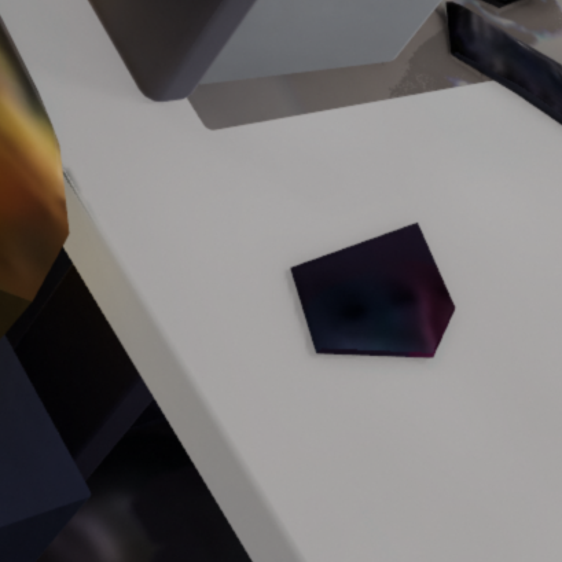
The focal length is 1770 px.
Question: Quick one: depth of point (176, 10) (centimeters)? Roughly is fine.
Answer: 114 cm

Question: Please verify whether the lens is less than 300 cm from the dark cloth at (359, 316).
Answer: yes

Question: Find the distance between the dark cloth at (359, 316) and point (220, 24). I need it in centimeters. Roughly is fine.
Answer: 21 cm

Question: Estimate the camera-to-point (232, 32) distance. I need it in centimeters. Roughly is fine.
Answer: 116 cm

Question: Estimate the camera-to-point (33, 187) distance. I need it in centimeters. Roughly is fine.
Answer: 108 cm

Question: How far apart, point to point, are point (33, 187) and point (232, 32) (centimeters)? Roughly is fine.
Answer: 18 cm

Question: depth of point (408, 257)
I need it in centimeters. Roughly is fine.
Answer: 121 cm

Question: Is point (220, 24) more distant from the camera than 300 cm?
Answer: no

